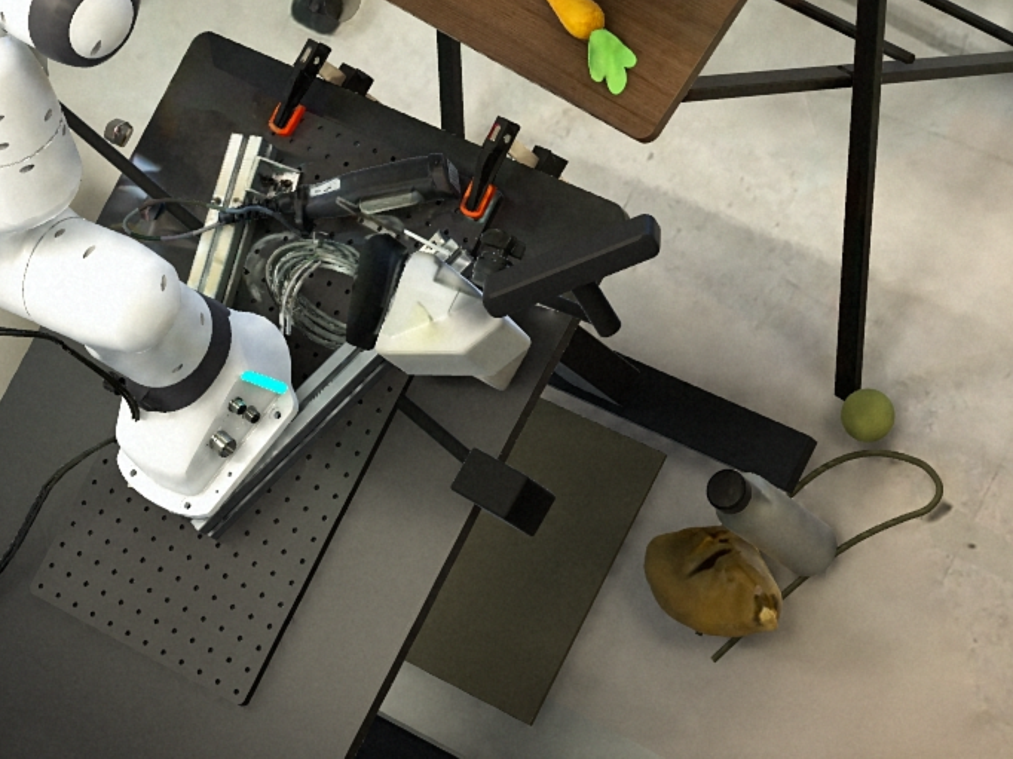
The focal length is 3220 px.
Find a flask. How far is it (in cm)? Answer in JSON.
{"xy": [780, 523], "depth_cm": 369.9}
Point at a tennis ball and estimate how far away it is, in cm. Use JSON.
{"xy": [871, 413], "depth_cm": 383.1}
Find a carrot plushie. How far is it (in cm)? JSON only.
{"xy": [582, 8], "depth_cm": 336.0}
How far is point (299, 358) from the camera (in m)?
3.397
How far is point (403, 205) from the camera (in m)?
3.360
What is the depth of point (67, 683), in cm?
340.7
